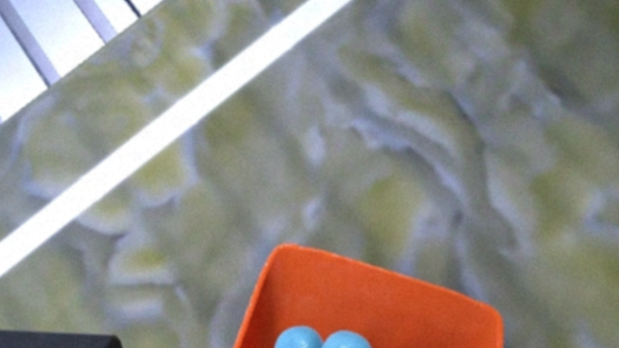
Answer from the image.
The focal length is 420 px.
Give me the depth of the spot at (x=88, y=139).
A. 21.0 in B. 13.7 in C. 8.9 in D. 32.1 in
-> C. 8.9 in
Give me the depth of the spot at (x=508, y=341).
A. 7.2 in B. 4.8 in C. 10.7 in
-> A. 7.2 in
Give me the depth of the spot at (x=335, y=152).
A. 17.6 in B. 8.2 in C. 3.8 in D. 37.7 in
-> B. 8.2 in
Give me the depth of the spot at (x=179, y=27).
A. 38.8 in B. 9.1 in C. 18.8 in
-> B. 9.1 in
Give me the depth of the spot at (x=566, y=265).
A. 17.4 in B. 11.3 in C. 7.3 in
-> C. 7.3 in
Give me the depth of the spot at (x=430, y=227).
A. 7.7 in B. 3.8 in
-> A. 7.7 in
